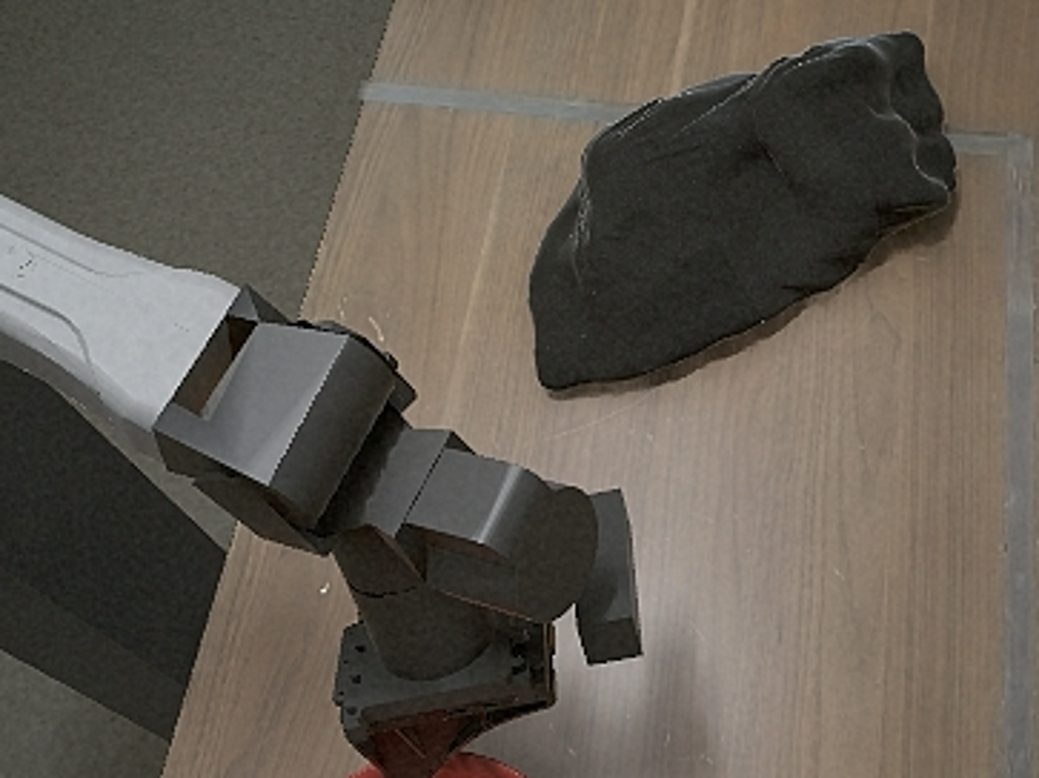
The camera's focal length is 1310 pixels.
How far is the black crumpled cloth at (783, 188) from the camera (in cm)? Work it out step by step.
Physical size ≈ 28.8 cm
Opposite edges: (529, 281), (943, 130)
Size in pixels = sqrt((943 - 529)^2 + (281 - 130)^2) = 441 px
Distance = focal length * physical size / size in pixels = 1310 * 28.8 / 441 = 85.6 cm
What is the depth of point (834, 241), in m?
0.819
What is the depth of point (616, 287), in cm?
79.1
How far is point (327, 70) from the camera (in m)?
2.080
